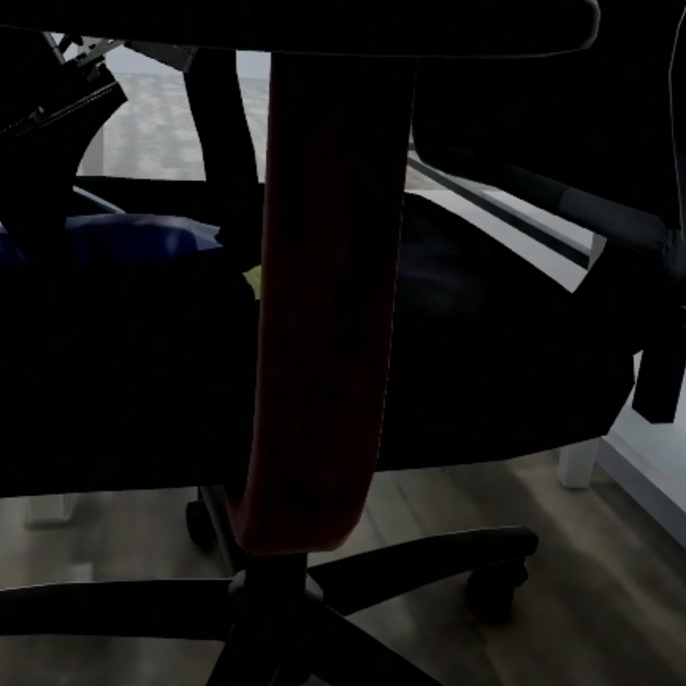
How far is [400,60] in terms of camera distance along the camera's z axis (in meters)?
0.32

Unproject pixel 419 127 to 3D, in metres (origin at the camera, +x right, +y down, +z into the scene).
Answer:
(0.078, -0.223, 0.867)

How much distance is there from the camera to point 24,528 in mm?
1032

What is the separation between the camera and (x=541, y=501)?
1.18 meters

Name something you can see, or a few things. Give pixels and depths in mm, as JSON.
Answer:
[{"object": "blue packet", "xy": [144, 233], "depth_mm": 541}, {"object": "chair", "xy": [401, 349], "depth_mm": 490}]

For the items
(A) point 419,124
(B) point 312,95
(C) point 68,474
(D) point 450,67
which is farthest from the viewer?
(A) point 419,124

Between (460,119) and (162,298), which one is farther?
(460,119)

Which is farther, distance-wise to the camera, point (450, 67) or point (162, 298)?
point (450, 67)

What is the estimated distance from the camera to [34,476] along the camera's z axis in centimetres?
40.5

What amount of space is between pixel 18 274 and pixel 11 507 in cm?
64.1

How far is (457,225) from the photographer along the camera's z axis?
78.5 centimetres

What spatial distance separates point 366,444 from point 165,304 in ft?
0.59

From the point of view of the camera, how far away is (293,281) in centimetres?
34.1

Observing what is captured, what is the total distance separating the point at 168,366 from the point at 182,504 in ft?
2.39

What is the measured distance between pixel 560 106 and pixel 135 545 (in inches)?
27.29

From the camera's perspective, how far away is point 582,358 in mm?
484

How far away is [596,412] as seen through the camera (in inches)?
19.44

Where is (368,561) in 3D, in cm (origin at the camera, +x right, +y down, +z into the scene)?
(2.3, 20.2, 80.0)
